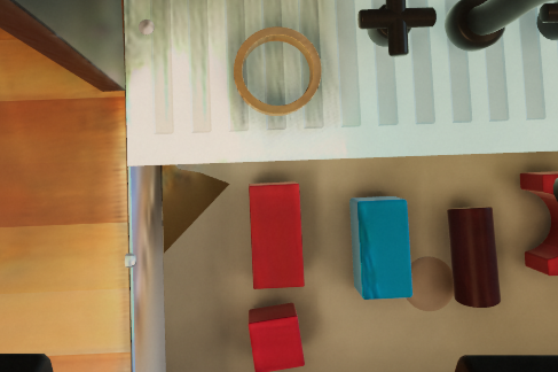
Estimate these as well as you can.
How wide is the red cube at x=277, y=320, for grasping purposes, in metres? 0.028 m
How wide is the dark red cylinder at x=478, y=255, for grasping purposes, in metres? 0.026 m
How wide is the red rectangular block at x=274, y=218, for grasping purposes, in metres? 0.029 m
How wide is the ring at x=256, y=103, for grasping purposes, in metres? 0.041 m
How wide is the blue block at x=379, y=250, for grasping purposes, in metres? 0.036 m
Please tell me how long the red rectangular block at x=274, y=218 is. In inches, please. 2.4 in
